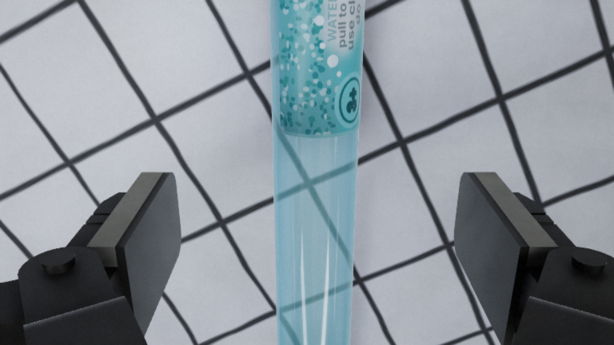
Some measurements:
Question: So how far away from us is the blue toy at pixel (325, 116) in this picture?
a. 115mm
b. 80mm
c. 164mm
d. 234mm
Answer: c. 164mm

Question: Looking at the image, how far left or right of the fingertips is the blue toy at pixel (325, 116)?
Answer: right by 3mm

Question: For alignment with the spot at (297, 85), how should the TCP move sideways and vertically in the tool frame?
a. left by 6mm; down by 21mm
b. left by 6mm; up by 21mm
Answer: b. left by 6mm; up by 21mm

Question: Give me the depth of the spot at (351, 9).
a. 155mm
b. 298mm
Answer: a. 155mm

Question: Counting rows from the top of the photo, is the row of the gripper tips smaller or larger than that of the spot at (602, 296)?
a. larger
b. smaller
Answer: b. smaller

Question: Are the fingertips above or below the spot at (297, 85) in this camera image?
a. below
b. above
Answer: a. below

